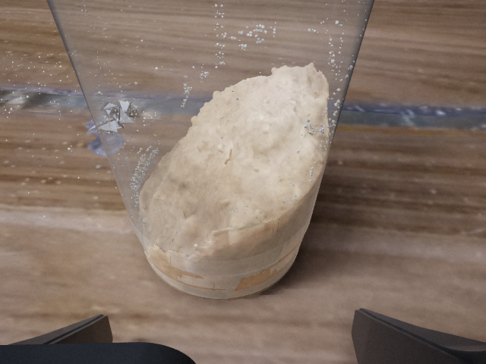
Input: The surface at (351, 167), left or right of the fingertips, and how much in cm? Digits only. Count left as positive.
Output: -5.3
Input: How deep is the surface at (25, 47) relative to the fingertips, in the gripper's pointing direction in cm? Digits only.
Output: 19.2
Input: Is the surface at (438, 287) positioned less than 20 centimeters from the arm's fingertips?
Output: yes
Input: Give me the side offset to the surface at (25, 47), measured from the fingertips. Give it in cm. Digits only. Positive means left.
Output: 11.8
